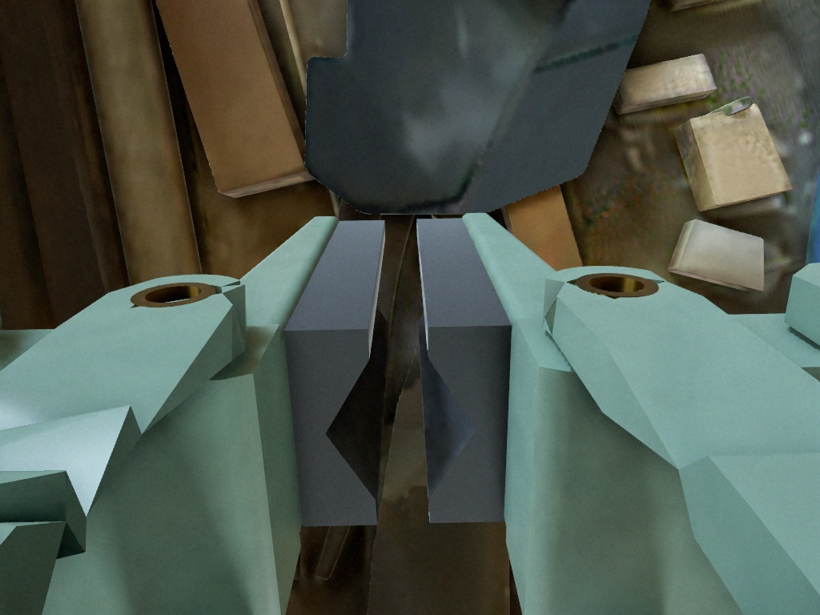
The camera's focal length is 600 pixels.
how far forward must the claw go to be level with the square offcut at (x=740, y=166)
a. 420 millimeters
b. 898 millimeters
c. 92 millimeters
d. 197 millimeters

c

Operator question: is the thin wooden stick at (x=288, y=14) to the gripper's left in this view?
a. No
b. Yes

b

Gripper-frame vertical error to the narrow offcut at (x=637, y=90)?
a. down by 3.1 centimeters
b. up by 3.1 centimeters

b

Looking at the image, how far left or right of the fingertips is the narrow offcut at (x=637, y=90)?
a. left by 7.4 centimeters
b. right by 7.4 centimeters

b

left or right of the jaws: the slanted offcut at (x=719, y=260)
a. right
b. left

a

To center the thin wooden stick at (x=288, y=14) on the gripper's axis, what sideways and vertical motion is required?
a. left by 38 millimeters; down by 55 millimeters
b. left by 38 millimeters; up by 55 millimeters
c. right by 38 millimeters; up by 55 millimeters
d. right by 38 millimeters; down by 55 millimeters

b

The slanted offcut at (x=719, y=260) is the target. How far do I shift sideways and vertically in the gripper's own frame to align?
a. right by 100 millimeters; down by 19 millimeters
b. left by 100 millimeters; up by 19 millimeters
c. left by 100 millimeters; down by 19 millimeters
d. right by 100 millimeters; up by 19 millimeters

a

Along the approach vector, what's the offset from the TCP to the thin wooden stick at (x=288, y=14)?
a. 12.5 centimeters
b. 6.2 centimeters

a

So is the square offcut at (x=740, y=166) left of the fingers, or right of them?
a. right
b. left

a

